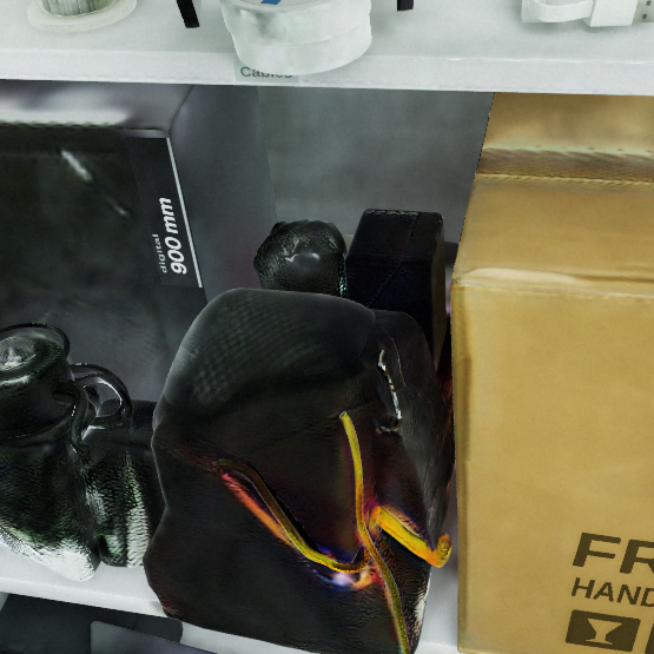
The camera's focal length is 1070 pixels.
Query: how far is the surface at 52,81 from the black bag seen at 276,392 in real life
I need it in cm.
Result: 26.5 cm
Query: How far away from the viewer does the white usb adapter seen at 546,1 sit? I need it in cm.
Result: 48.0 cm
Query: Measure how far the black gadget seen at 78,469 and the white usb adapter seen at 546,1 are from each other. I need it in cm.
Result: 44.3 cm
